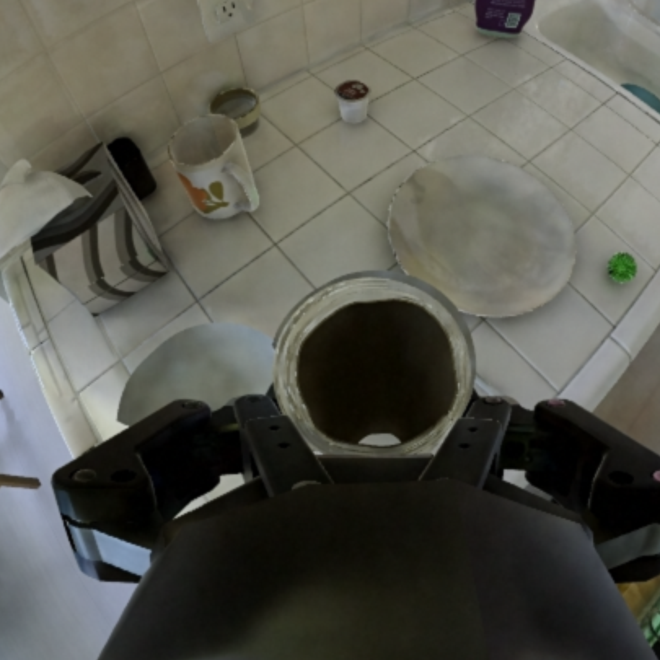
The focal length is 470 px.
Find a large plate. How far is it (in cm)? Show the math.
Position in the image: (455, 235)
Endpoints: (405, 180), (561, 287)
Apparent span = √((561 - 405)² + (287 - 180)²) = 189 px
True span ≈ 21.6 cm
Distance from the camera = focal length × true span / apparent span = 470 × 21.6 / 189 = 53.7 cm
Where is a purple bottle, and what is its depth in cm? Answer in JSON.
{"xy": [502, 2], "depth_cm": 66.4}
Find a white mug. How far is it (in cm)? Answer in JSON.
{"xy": [209, 189], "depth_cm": 49.0}
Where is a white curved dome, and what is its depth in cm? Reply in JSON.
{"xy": [18, 209], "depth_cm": 36.5}
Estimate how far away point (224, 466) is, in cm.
12.5
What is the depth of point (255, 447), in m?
0.097
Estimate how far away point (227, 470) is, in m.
0.125
